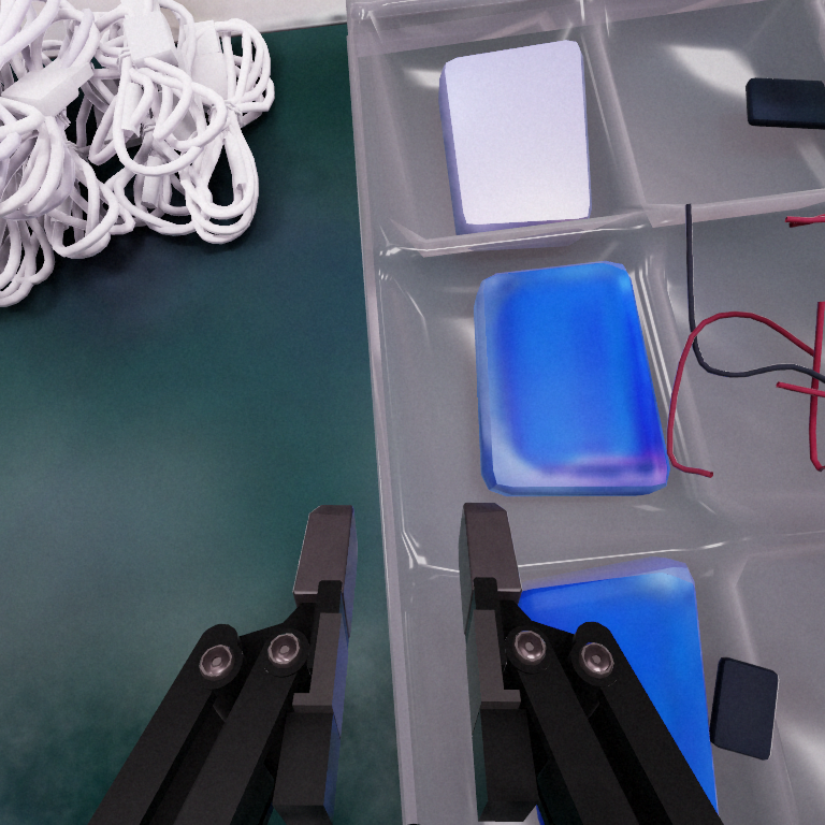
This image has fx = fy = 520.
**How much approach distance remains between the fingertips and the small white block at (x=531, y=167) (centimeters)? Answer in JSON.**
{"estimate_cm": 12.1}

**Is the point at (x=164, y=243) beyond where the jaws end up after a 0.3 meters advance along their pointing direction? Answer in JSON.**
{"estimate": false}

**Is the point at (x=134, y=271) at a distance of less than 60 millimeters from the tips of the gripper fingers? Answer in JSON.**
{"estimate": false}

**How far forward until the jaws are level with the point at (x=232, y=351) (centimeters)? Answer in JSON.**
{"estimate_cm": 8.8}

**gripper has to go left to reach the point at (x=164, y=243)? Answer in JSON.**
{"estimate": true}

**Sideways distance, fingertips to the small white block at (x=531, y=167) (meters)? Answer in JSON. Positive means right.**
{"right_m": 0.041}

